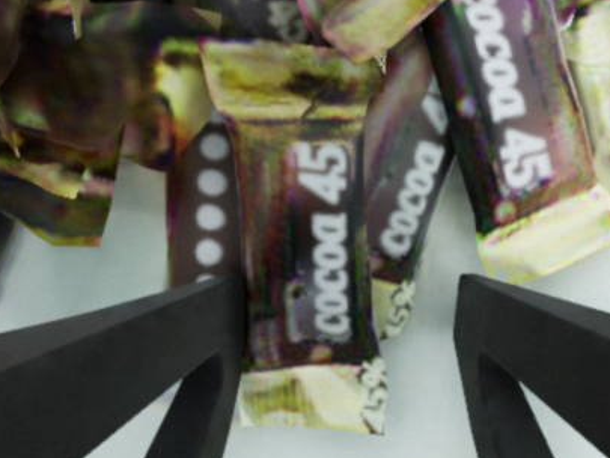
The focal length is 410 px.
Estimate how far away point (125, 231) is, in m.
0.080
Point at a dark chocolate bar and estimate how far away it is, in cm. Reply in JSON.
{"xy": [311, 333], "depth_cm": 7.0}
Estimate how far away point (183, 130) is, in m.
0.070
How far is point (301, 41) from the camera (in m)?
0.068
